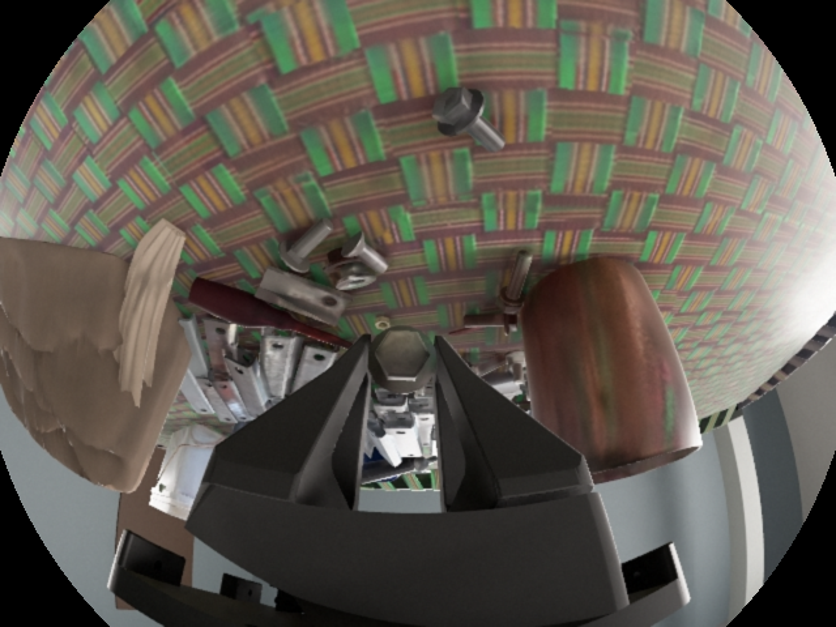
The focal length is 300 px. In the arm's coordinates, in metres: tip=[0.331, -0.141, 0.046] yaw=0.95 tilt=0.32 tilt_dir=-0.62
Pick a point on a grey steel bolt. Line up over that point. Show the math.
Grey steel bolt: at (303, 247)
Where the gripper would land: (407, 216)
Gap right in the picture ≈ -0.059 m
Gap up in the picture ≈ -0.010 m
Picture right, in the arm's axes = (cos(yaw), sin(yaw)) = (cos(0.95), sin(0.95)) = (0.582, 0.813)
Picture up, in the arm's axes = (-sin(yaw), cos(yaw)) = (-0.813, 0.582)
Move = gap right × picture right + gap up × picture up = -0.059 × (0.582, 0.813) + (-0.010) × (-0.813, 0.582) = (-0.026, -0.054) m
New position = tip + move = (0.331, -0.141) + (-0.026, -0.054) = (0.305, -0.195) m
Length of the move = √((-0.026)² + (-0.054)²) = 0.060 m
Already lined up (within 0.02 m)? 0.060 ≥ 0.02, so no
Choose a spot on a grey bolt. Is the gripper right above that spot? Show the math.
Grey bolt: at (378, 263)
Where the gripper would land: (407, 216)
Gap right in the picture ≈ -0.017 m
Gap up in the picture ≈ -0.029 m
Picture right, in the arm's axes = (cos(yaw), sin(yaw)) = (cos(0.95), sin(0.95)) = (0.582, 0.813)
Picture up, in the arm's axes = (-sin(yaw), cos(yaw)) = (-0.813, 0.582)
Move = gap right × picture right + gap up × picture up = -0.017 × (0.582, 0.813) + (-0.029) × (-0.813, 0.582) = (0.014, -0.031) m
New position = tip + move = (0.331, -0.141) + (0.014, -0.031) = (0.345, -0.172) m
Length of the move = √(0.014² + (-0.031)²) = 0.034 m
Lined up (within 0.02 m)? 0.034 ≥ 0.02, so no
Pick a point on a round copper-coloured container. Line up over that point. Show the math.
Round copper-coloured container: at (581, 335)
Where the gripper would land: (407, 216)
Gap right in the picture ≈ 0.100 m
Gap up in the picture ≈ -0.025 m
Picture right, in the arm's axes = (cos(yaw), sin(yaw)) = (cos(0.95), sin(0.95)) = (0.582, 0.813)
Picture up, in the arm's axes = (-sin(yaw), cos(yaw)) = (-0.813, 0.582)
Move = gap right × picture right + gap up × picture up = 0.100 × (0.582, 0.813) + (-0.025) × (-0.813, 0.582) = (0.079, 0.067) m
New position = tip + move = (0.331, -0.141) + (0.079, 0.067) = (0.410, -0.074) m
Length of the move = √(0.079² + 0.067²) = 0.104 m
Already lined up (within 0.02 m)? 0.104 ≥ 0.02, so no
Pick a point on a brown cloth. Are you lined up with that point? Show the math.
Brown cloth: at (84, 319)
Where the gripper would land: (407, 216)
Gap right in the picture ≈ -0.242 m
Gap up in the picture ≈ -0.014 m
Picture right, in the arm's axes = (cos(yaw), sin(yaw)) = (cos(0.95), sin(0.95)) = (0.582, 0.813)
Picture up, in the arm's axes = (-sin(yaw), cos(yaw)) = (-0.813, 0.582)
Move = gap right × picture right + gap up × picture up = -0.242 × (0.582, 0.813) + (-0.014) × (-0.813, 0.582) = (-0.129, -0.205) m
New position = tip + move = (0.331, -0.141) + (-0.129, -0.205) = (0.202, -0.346) m
Length of the move = √((-0.129)² + (-0.205)²) = 0.242 m
Lined up (within 0.02 m)? 0.242 ≥ 0.02, so no
